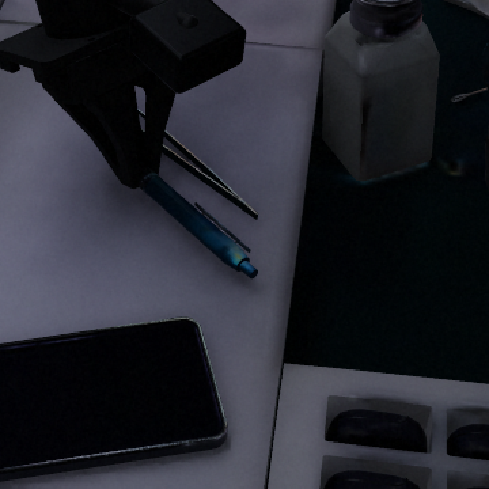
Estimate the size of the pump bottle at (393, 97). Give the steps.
Real span ≈ 7.3 cm
Opposite edges: (323, 94), (435, 99)
Span in the image = √((435 − 323)² + (99 − 94)²) = 112 px
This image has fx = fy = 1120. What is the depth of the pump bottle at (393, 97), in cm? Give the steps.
Depth = focal length × real span ÷ span in the image = 1120 × 7.3 ÷ 112 = 73.0 cm
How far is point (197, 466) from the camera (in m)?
0.532
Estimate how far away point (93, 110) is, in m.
0.608
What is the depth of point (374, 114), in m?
0.706
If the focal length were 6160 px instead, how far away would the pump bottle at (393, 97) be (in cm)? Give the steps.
Depth = focal length × real span ÷ span in the image = 6160 × 7.3 ÷ 112 = 401.5 cm
